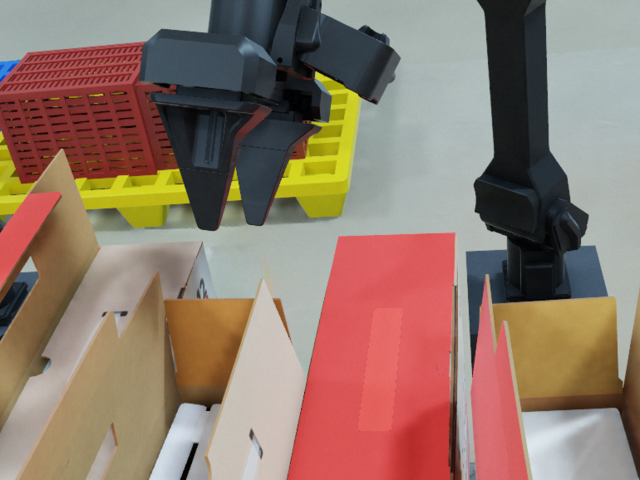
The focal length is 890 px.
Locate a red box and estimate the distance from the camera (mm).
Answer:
(376, 330), 560 mm

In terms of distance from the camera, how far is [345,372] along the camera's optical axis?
53.3 centimetres

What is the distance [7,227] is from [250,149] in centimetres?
16.2

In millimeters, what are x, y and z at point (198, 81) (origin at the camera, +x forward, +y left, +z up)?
(435, 60, 78)

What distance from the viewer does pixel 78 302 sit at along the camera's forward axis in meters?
0.632

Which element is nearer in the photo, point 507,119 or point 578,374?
point 578,374

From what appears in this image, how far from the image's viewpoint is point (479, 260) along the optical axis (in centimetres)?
98.1

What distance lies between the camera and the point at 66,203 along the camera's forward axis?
0.645 meters

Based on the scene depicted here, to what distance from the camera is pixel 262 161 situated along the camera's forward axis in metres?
0.575

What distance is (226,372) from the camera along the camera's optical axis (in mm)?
542

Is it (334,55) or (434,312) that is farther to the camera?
(434,312)

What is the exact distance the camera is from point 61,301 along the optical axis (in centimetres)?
63.0

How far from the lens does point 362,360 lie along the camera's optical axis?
0.539m

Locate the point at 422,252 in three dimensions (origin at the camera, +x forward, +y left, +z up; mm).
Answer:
(623, -72, -9)

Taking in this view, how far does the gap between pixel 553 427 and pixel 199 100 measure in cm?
26.4

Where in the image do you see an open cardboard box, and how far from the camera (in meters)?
(540, 373), 0.496 meters

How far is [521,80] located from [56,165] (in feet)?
1.263

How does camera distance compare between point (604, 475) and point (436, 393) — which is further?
point (436, 393)

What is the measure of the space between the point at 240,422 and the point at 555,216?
47.6cm
